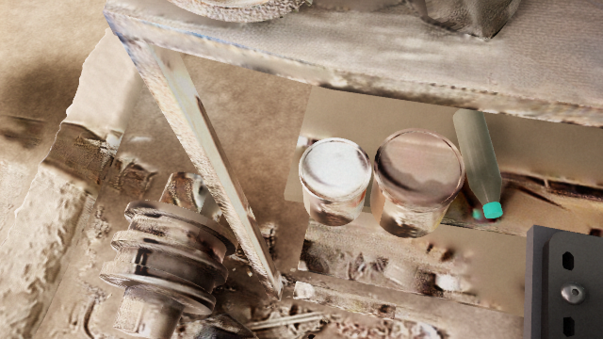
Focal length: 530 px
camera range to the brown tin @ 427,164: 61 centimetres.
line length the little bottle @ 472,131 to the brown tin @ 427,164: 12 centimetres.
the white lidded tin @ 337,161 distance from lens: 63 centimetres.
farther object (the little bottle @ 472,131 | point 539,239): The little bottle @ 472,131.
